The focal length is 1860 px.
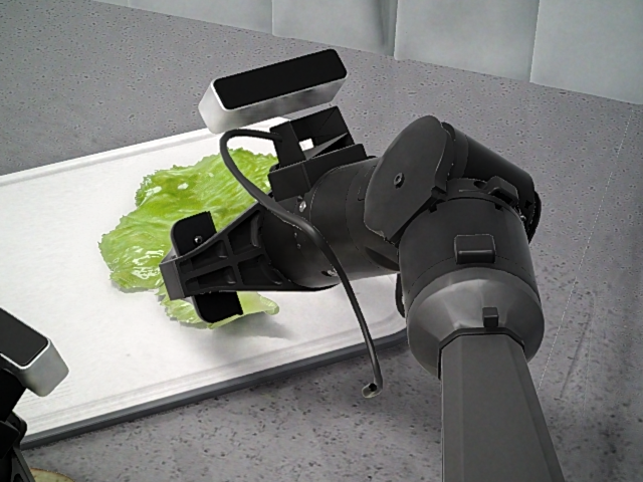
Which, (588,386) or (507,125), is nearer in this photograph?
(588,386)

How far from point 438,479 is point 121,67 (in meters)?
0.44

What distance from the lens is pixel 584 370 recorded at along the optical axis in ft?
3.48

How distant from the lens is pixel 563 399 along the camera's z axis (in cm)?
104.2

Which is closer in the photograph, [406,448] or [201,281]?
[201,281]

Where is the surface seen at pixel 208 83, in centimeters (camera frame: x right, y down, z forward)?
(-7.8, -10.8, 127.9)

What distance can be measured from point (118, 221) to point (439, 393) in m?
0.24

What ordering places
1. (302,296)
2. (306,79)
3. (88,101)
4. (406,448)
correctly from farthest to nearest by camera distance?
(88,101), (302,296), (406,448), (306,79)

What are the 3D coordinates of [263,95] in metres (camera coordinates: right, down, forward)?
(-0.029, -0.072, 0.916)

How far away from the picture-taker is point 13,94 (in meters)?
1.27

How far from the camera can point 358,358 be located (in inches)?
42.00

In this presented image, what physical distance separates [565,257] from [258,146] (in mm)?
216

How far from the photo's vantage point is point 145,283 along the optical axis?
110.1cm

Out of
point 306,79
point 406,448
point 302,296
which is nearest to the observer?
point 306,79

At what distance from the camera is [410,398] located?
1.04 m

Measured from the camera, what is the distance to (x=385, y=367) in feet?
3.48

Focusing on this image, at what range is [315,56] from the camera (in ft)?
3.08

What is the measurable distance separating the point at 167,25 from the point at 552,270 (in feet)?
1.21

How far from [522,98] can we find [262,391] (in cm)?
33.3

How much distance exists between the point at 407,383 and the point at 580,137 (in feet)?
0.87

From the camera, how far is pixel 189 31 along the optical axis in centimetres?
132.9

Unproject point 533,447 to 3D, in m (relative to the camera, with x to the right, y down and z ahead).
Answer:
(0.079, 0.077, 0.690)

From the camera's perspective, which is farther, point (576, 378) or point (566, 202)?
point (566, 202)
